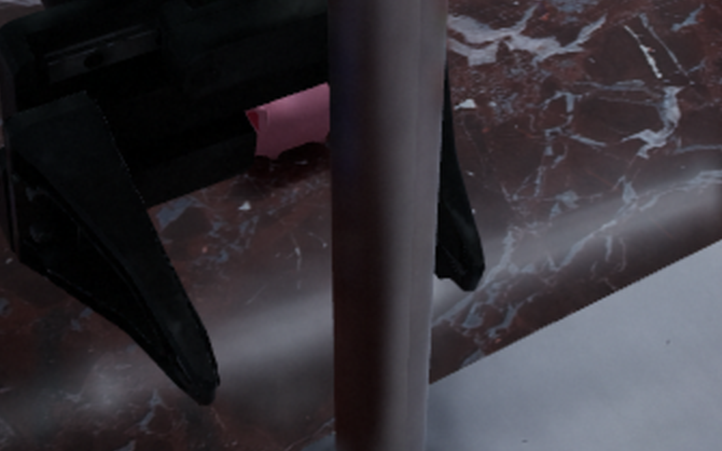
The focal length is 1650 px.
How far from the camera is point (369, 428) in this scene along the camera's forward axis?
15.92 inches

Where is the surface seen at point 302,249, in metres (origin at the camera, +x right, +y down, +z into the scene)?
(-0.020, 0.008, 0.585)

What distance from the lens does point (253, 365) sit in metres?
0.552

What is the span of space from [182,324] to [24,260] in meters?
0.071

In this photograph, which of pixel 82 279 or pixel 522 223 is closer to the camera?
pixel 82 279

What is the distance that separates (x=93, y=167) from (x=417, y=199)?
9.9cm

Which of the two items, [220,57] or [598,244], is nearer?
[220,57]

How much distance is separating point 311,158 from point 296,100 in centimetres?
2.5

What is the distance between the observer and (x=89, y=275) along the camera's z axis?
0.444 metres

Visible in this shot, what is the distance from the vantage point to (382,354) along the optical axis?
38.2 centimetres

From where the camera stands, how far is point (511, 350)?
0.475 meters

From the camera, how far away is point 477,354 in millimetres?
556

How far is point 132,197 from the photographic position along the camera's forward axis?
41.0 cm

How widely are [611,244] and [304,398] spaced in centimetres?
12.7

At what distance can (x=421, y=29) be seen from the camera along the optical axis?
31.2 centimetres

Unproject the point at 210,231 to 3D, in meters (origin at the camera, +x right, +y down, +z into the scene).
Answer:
(-0.053, 0.002, 0.590)

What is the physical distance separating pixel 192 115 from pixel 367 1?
16.2 centimetres

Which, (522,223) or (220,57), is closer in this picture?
(220,57)

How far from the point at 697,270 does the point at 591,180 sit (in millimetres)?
119

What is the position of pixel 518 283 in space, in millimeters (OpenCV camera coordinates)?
(55, 20, 576)

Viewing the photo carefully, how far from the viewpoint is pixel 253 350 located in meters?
0.556
